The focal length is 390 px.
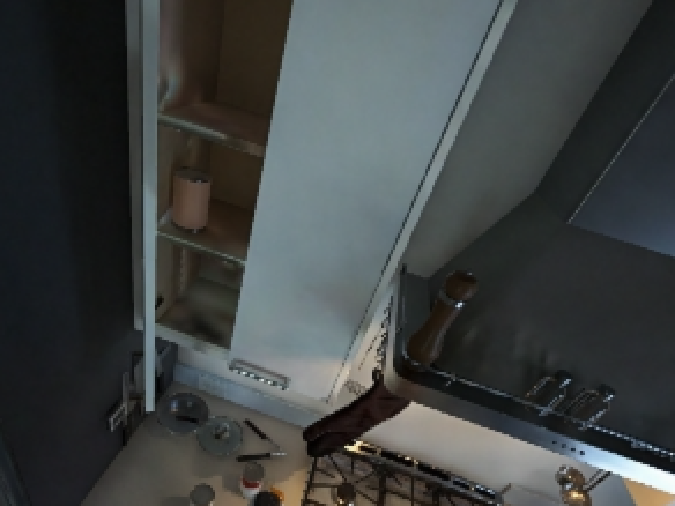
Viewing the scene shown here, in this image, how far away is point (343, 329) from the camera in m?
0.922

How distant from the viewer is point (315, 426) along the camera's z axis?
999 mm

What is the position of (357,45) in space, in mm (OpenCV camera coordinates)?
(20, -316, 709)

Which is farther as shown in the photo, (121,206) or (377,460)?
(377,460)

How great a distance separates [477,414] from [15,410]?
3.038ft

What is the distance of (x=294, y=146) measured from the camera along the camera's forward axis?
77.9 centimetres

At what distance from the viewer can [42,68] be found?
58.9 cm

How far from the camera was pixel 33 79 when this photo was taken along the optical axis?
576mm

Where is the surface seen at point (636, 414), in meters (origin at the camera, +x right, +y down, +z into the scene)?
(0.601, 0.344, 0.820)

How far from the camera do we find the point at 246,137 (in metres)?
0.828

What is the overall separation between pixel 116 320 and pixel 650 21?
1.297 m

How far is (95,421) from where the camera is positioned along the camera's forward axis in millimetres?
954

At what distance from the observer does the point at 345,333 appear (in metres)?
0.927

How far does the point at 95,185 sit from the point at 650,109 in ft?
3.295

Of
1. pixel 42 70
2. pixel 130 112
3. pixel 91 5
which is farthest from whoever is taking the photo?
pixel 130 112

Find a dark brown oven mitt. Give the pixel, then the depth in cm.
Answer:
[371,407], 99.4 cm

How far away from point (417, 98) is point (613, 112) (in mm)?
415

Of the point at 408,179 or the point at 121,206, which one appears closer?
the point at 408,179
